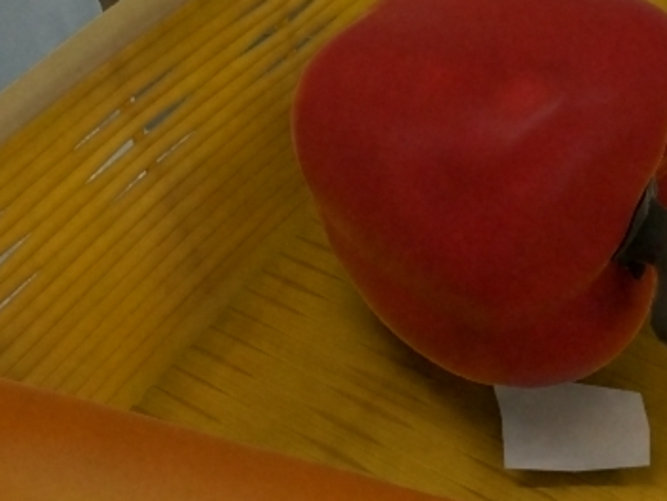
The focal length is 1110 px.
Query: Checking: how far is the surface at [366, 416] from the red pepper at [508, 131], in centimetres? Format: JSON
Result: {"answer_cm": 7.5}
Query: Checking: how far is the surface at [393, 147] from the surface at [63, 111], in centimetres? Format: JSON
Result: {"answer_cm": 7.2}
Query: Checking: how far is the surface at [27, 251] from the surface at [294, 177], in centimetres? Format: JSON
Result: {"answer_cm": 6.5}
Query: Checking: how far is the surface at [658, 105] from the surface at [143, 308], in centimetres? Format: JSON
Result: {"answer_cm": 11.1}
